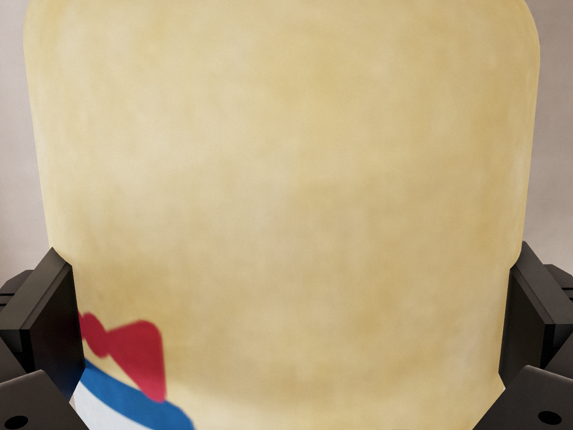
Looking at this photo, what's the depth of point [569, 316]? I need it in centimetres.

Roughly 11.3 centimetres.

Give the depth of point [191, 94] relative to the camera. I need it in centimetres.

Approximately 10.5 centimetres.

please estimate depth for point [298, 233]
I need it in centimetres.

I'd estimate 11.0 centimetres.

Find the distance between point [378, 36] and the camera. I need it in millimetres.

I'd estimate 102 millimetres.

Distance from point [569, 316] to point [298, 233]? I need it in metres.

Close to 0.045 metres.

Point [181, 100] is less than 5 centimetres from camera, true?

No

